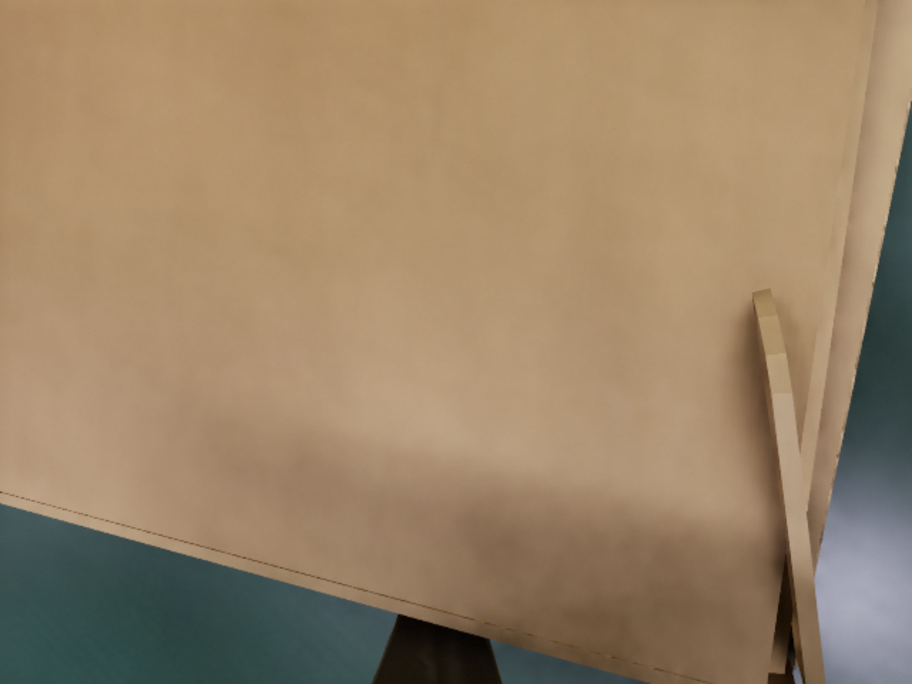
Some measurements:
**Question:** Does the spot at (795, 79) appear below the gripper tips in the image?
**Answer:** no

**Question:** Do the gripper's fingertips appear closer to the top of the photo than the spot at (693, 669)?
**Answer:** yes

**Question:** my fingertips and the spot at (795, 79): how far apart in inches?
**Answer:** 3.2

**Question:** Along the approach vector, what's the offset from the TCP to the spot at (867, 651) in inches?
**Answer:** 0.3

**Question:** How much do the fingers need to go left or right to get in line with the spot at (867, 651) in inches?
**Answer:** 3.1 right

